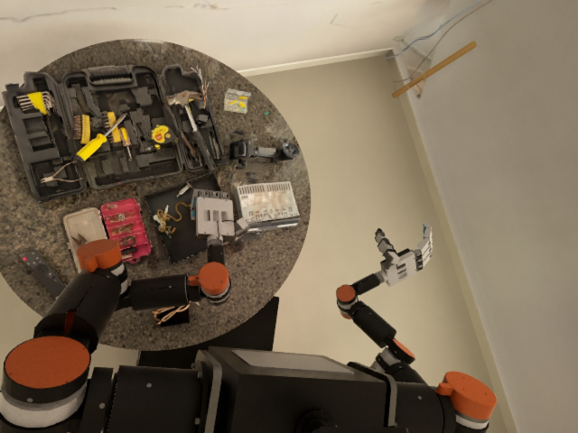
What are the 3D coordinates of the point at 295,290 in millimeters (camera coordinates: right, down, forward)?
(36, 397, 2150)

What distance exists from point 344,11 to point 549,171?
1199 mm

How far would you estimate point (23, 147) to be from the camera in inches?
42.87

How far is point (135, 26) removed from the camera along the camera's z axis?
1434 mm

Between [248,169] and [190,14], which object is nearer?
[248,169]

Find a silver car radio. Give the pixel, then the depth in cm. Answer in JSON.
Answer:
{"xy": [260, 196], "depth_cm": 130.0}

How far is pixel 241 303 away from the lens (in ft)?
4.219

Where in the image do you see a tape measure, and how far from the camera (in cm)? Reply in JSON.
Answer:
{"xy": [163, 135], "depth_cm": 119.5}

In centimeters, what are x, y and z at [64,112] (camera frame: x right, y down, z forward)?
(-63.1, -29.3, 113.6)

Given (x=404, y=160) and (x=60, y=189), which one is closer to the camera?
(x=60, y=189)

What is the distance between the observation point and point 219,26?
1618 mm

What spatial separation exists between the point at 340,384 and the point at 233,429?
0.213m

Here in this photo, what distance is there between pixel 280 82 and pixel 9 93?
1437 millimetres

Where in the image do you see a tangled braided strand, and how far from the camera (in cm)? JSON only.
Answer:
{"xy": [163, 219], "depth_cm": 121.5}

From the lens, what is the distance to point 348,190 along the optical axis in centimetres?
234.8

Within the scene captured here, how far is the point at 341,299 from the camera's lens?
137.1 centimetres

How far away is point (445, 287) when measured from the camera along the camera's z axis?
2.524 m

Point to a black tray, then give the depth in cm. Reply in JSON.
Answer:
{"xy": [181, 244], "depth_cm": 123.7}

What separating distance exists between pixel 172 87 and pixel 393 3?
48.38 inches

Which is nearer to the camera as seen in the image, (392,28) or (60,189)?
(60,189)

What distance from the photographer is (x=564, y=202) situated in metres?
1.847

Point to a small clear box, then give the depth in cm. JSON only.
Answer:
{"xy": [238, 93], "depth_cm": 130.2}

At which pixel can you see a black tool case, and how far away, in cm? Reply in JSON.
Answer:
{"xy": [50, 141], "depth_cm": 112.6}
